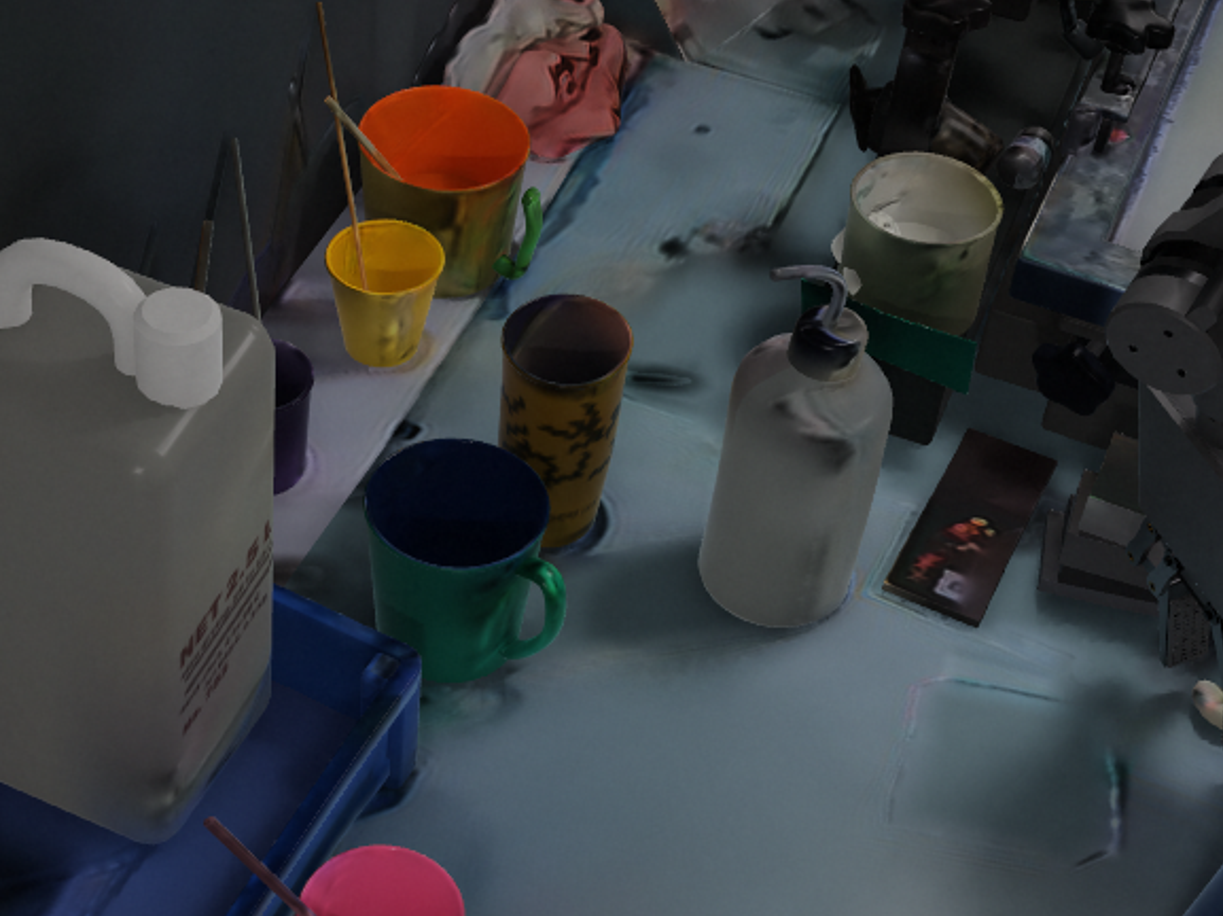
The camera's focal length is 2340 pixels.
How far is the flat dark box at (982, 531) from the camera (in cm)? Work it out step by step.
True size ≈ 5.2 cm
Edge pixels: (926, 504), (1015, 547)
Apparent size = √((1015 − 926)² + (547 − 504)²) = 99 px
Depth = focal length × true size / apparent size = 2340 × 5.2 / 99 = 122.9 cm
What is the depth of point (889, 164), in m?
1.289
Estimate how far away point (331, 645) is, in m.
1.086
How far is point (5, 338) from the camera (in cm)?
92.7
